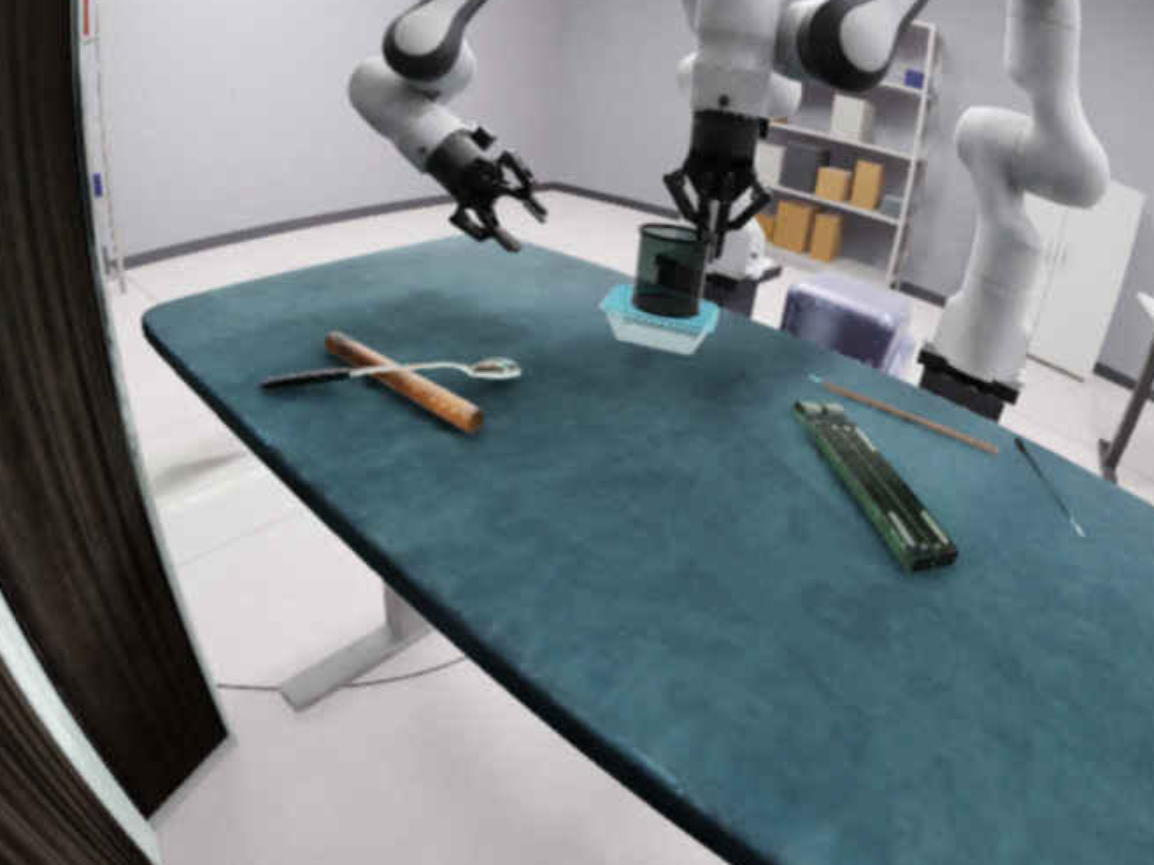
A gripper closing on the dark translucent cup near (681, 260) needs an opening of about 8.0 centimeters.
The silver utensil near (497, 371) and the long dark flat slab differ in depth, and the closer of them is the long dark flat slab.
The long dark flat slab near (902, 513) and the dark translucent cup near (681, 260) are 36.1 centimeters apart.
